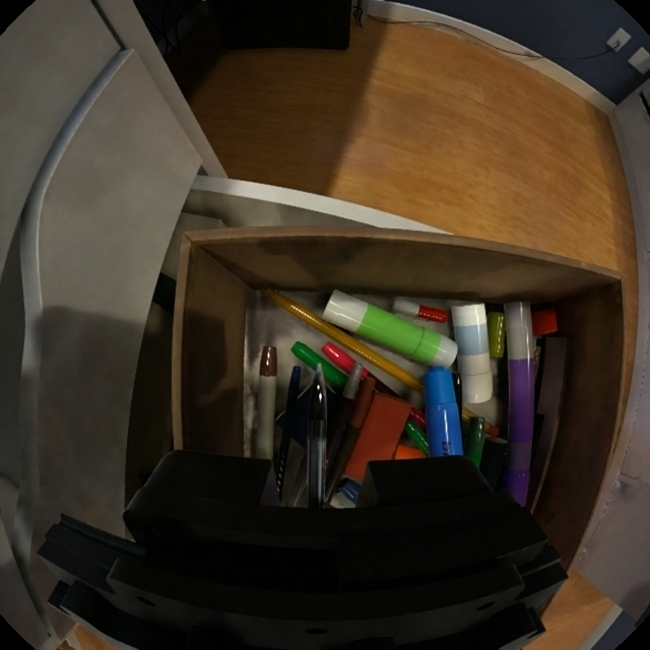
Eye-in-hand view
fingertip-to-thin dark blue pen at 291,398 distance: 6.1 cm.
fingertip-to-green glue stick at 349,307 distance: 10.8 cm.
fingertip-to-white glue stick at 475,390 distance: 11.0 cm.
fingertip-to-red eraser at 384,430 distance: 5.7 cm.
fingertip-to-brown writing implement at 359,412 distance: 5.7 cm.
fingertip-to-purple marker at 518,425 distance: 12.6 cm.
